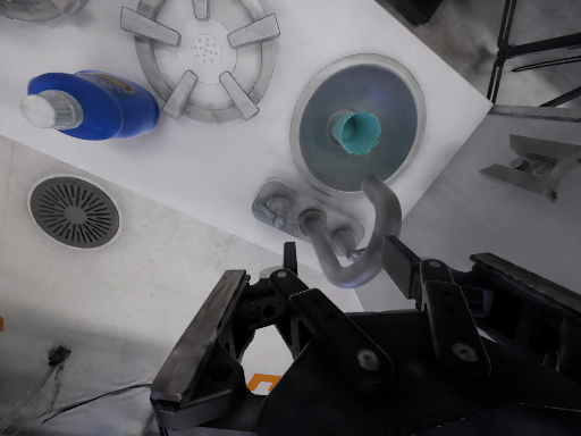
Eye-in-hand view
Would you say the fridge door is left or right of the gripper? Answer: right
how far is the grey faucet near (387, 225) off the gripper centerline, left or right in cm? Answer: right 4.2 cm
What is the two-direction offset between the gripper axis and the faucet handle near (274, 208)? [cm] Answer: left 4.6 cm / down 1.0 cm
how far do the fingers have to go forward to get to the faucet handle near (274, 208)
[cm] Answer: 13.2 cm
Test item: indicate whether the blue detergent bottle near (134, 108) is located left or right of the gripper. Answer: left
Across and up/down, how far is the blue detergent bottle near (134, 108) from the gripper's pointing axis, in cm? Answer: left 15.9 cm / up 9.1 cm
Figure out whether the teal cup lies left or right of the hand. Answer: right
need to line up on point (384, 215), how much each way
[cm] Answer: right 4.1 cm / up 1.3 cm
